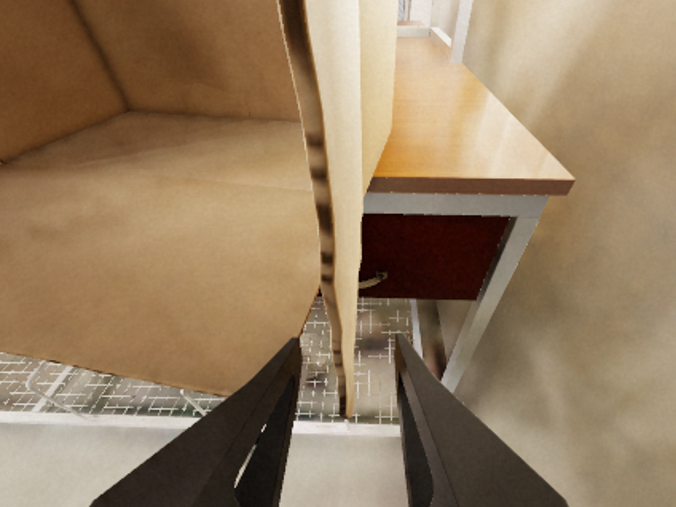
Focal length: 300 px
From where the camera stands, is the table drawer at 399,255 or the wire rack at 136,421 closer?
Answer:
The table drawer
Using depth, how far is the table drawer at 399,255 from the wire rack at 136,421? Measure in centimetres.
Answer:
About 98 centimetres
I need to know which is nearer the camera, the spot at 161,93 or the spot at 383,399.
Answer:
The spot at 161,93
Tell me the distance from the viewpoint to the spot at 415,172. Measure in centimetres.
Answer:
About 29 centimetres
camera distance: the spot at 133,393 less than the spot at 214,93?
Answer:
No
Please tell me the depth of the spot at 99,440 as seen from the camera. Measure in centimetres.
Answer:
About 97 centimetres
